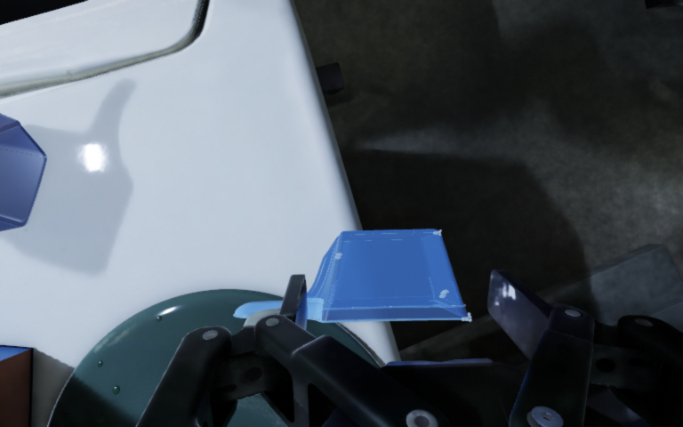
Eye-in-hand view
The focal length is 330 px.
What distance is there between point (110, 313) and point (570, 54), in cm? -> Approx. 149.1 cm.
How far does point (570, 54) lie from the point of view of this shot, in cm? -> Approx. 116.6 cm.
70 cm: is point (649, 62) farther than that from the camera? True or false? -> True.
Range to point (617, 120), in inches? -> Approx. 45.6 in.
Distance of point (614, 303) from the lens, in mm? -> Approx. 1081 mm.
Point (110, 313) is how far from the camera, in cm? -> Approx. 21.9 cm.
